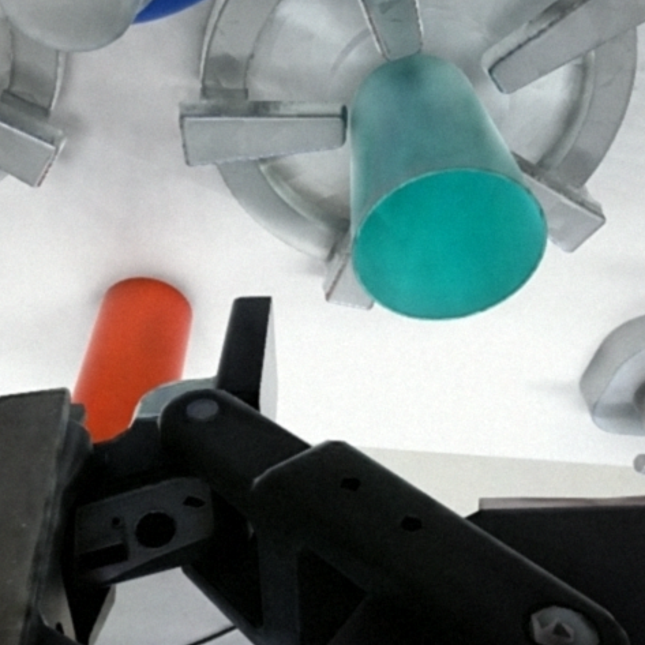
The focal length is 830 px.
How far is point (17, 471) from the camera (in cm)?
9.5
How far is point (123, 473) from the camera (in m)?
0.109
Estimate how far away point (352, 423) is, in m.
0.371
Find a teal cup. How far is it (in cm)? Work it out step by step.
Location: (412, 209)
Edge pixels: (449, 61), (449, 320)
Apparent size = 320 - 61 = 259 px
True size: about 7.4 cm
Depth = focal length * true size / apparent size = 830 * 7.4 / 259 = 23.7 cm
